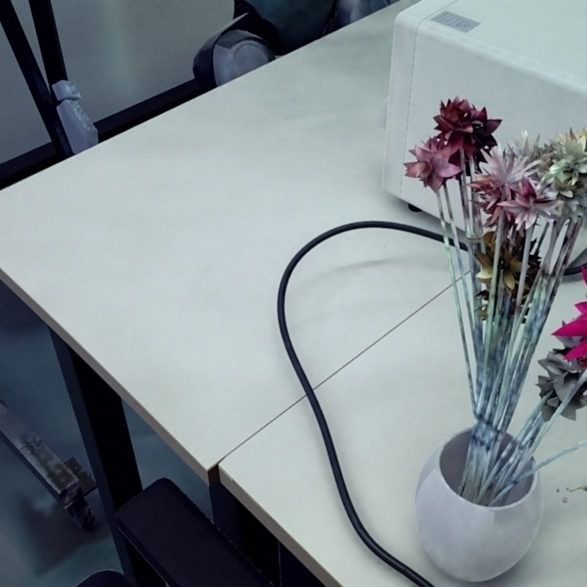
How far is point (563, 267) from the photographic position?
43.4cm

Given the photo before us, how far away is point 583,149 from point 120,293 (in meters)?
0.416

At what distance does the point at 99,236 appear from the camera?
74.5cm

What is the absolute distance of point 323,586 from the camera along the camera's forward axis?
0.680 m

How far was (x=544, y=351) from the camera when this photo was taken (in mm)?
636

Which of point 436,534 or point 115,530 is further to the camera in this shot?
point 115,530

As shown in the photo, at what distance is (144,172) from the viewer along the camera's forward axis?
816mm

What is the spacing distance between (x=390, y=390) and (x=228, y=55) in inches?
27.34

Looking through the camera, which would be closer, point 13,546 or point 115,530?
point 115,530

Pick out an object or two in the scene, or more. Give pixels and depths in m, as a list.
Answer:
- colourful dried flower bouquet (506,274): 0.437 m

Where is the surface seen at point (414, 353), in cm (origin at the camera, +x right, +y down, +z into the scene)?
(9.2, 4.5, 63.6)

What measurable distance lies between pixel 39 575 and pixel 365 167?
925 mm

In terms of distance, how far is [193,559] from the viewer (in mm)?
626

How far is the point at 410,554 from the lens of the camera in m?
0.516

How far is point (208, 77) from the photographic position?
1.200 meters

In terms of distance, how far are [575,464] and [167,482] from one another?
31.4cm

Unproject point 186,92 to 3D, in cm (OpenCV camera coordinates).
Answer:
(-27.8, -52.2, 217.5)

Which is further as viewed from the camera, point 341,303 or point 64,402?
point 64,402
